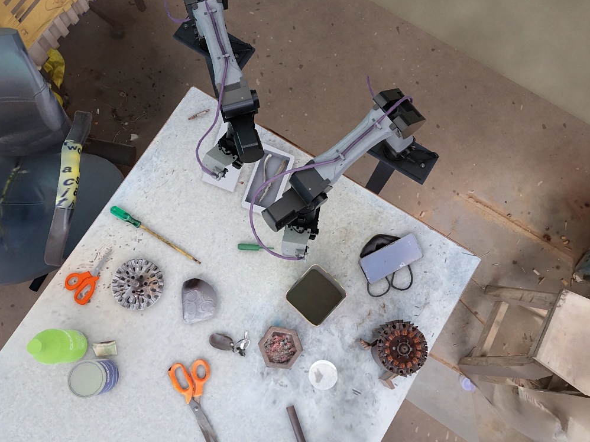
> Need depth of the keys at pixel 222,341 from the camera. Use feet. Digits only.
4.6
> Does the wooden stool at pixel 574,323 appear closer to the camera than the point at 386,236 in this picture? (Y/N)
N
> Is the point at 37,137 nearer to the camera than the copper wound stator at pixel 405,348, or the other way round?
copper wound stator at pixel 405,348
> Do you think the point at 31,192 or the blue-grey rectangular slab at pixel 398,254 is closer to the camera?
blue-grey rectangular slab at pixel 398,254
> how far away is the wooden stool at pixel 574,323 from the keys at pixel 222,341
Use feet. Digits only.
3.6
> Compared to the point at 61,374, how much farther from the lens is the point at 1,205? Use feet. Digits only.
1.2
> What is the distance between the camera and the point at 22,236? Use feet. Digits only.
5.7
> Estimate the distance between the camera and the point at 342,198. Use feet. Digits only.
4.9
